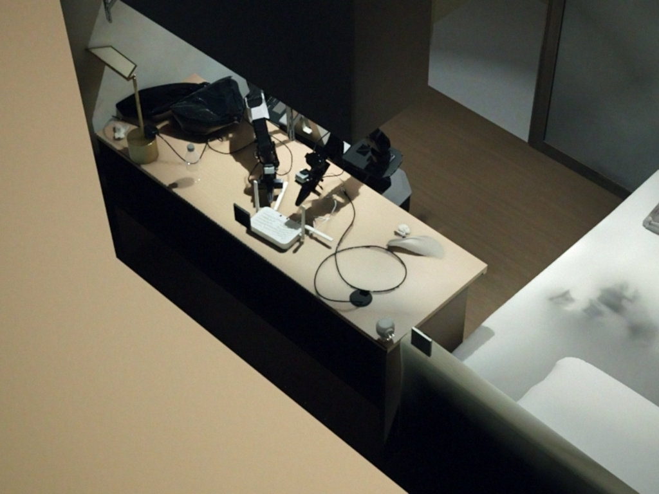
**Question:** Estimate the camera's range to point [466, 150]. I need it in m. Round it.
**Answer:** 6.0 metres, roughly.

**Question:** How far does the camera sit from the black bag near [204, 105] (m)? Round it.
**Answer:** Somewhere near 5.0 metres.

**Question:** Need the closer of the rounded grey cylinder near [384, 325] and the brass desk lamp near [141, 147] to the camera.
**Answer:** That would be the rounded grey cylinder.

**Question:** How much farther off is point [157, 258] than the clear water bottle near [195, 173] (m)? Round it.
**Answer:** Close to 0.8 metres.

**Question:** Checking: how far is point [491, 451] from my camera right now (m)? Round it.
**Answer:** The depth is 4.1 metres.

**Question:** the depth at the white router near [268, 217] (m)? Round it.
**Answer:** Around 4.6 metres.

